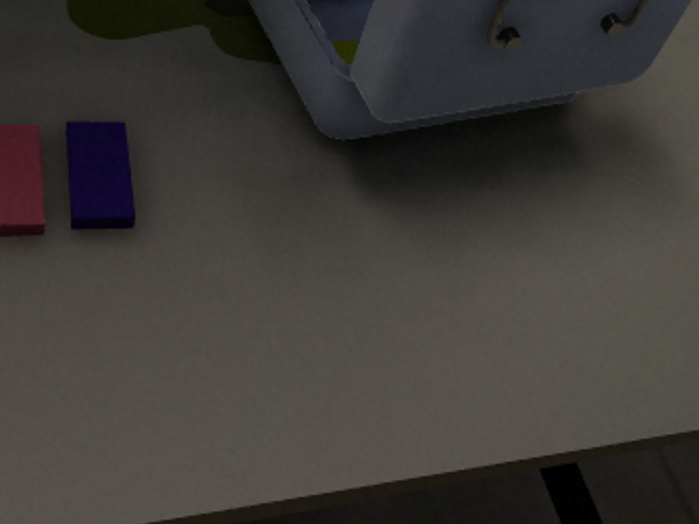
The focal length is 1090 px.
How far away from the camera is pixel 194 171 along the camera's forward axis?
396 millimetres

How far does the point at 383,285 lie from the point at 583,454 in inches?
3.54

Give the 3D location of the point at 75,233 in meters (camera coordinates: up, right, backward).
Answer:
(0.010, -0.091, -0.367)

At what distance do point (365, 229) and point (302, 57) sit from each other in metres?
0.072

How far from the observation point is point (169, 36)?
436 mm

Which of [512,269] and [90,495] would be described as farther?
[512,269]

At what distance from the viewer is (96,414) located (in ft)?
1.082

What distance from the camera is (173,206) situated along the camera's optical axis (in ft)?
1.259

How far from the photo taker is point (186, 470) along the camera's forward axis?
325 millimetres

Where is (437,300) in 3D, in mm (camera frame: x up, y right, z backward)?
(-13, 31, -385)

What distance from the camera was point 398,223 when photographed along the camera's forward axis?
1.321 ft

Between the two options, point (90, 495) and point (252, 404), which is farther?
point (252, 404)

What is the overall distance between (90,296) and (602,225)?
0.649ft

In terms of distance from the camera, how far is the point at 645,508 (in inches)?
48.38

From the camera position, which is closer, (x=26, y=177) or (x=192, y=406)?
(x=192, y=406)

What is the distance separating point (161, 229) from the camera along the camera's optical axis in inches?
14.82

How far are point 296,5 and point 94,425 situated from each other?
0.574ft
